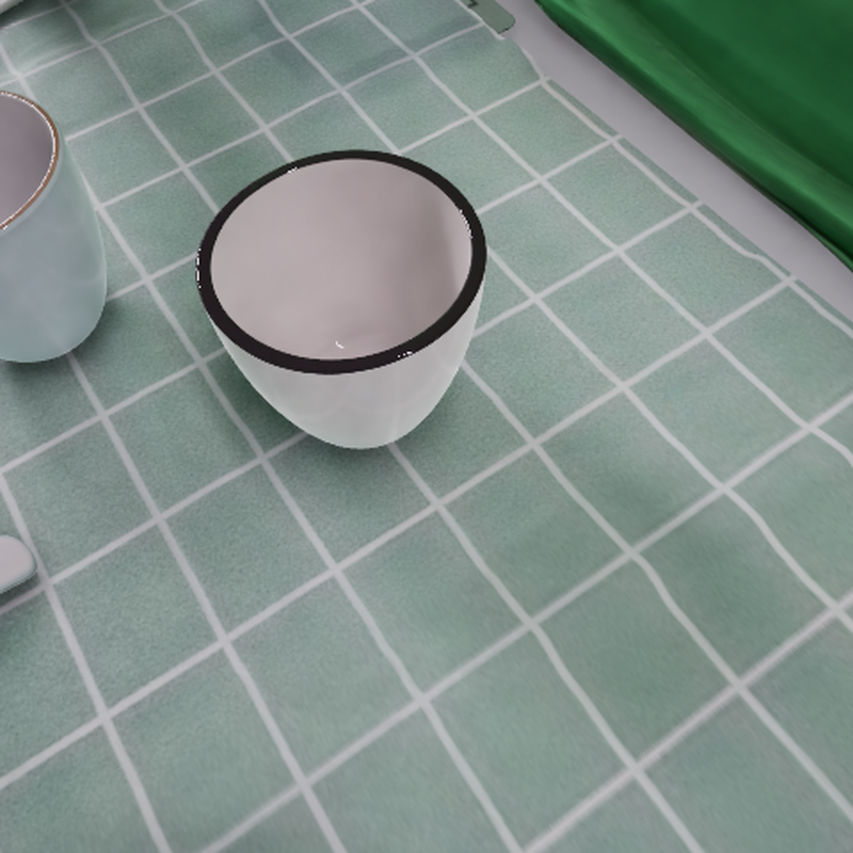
Input: Not the length, the width: how wide is the white cup at column 338, row 255 (meters)? Answer in JSON.
Output: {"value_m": 0.078}
Input: What's the z-distance of the white cup at column 338, row 255 from the camera (meters)? Answer in JSON.
Output: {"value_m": 0.249}
